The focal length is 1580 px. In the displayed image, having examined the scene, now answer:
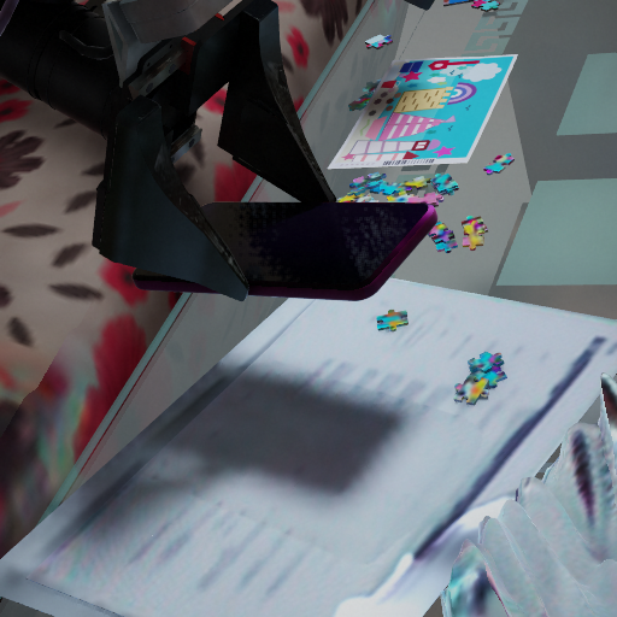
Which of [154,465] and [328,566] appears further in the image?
[154,465]

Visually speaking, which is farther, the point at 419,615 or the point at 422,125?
the point at 422,125

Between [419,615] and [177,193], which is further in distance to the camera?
[177,193]

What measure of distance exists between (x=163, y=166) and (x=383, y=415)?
19.2 centimetres

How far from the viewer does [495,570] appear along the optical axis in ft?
2.246

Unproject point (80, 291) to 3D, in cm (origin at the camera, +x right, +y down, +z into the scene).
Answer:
(-17.2, -1.3, 118.7)

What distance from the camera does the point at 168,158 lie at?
80.5cm

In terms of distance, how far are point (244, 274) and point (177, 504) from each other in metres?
0.131

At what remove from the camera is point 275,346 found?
962 millimetres

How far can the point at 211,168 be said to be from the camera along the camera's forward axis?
1.358m

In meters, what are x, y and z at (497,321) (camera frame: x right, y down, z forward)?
(0.111, 0.007, 0.929)

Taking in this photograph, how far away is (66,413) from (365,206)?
0.349m

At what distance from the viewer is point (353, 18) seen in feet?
5.568

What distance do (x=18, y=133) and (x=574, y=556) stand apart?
800 millimetres

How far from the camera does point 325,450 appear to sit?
0.867m

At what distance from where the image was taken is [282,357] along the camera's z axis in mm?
951

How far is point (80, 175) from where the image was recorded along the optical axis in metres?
1.298

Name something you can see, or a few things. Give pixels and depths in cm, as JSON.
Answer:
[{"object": "seaside scene picture card", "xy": [450, 97], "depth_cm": 118.1}, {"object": "black phone", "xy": [271, 247], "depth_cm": 86.4}]
